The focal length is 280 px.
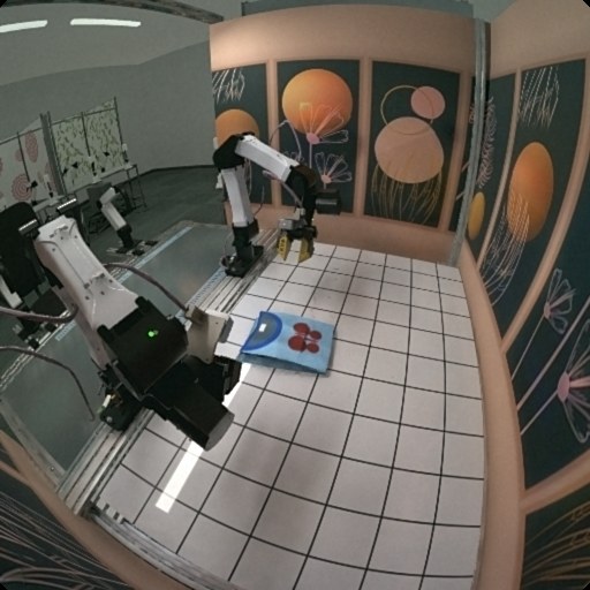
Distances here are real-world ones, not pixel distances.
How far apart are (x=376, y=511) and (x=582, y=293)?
48.3 cm

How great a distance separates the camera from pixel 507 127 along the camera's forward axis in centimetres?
53.5

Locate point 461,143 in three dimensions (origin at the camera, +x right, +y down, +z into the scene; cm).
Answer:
(58.7, -53.5, 78.4)

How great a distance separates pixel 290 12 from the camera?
2.178 feet

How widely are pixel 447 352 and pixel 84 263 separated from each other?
2.529 ft

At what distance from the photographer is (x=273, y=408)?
0.559 metres

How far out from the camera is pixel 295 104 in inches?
35.38

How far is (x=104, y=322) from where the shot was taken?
23.4cm

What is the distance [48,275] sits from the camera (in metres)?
0.300

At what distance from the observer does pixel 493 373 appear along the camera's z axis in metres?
0.531

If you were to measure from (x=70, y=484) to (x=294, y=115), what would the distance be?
51.19 inches

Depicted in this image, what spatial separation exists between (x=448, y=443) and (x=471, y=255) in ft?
2.148

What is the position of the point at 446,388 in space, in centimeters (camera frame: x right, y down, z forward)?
(35.1, 21.7, 56.9)

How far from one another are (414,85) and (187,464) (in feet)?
4.054

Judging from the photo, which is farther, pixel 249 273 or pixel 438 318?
pixel 249 273

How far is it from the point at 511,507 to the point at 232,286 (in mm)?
929

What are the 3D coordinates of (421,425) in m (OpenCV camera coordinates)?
(0.261, 0.270, 0.505)

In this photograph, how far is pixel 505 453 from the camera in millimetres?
373

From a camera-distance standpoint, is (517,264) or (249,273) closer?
(517,264)

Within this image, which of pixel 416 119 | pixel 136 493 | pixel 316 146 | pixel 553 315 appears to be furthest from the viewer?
pixel 316 146

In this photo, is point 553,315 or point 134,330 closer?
point 134,330

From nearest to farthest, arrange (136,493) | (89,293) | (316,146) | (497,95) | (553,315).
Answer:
(89,293) → (553,315) → (136,493) → (497,95) → (316,146)

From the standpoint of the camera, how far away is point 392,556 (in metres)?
0.305
